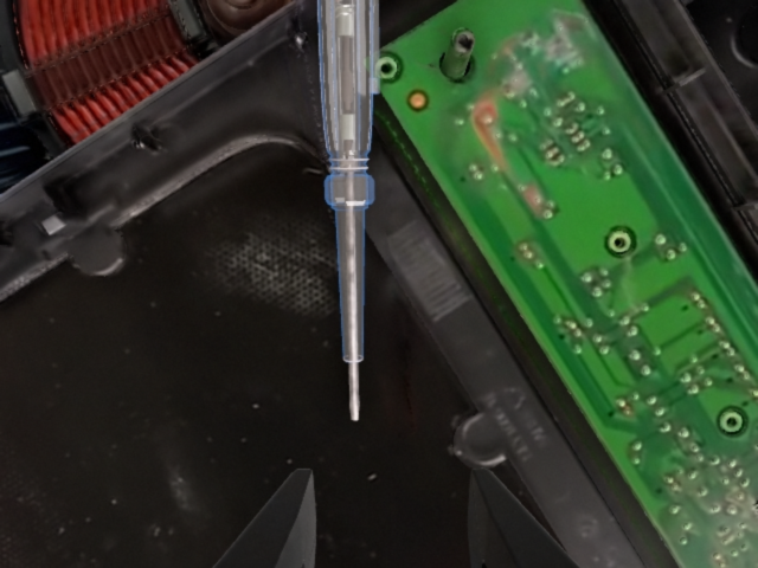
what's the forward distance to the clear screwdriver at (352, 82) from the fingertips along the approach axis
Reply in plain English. 0.093 metres in the pointing direction.
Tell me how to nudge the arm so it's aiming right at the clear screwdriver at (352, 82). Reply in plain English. 0.010 metres left and 0.058 metres up, roughly.
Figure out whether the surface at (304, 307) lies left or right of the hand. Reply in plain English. Confirmed: left.
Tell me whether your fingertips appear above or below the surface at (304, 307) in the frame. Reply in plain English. In the frame, the fingertips are below the surface at (304, 307).
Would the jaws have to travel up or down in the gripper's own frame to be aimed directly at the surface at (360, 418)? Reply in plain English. Go down.
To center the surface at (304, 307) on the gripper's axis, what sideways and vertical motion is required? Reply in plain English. Move the gripper 0.026 metres left and 0.011 metres down.
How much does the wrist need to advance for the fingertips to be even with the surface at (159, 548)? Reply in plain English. Estimated 0.065 metres.
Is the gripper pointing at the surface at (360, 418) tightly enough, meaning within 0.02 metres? No
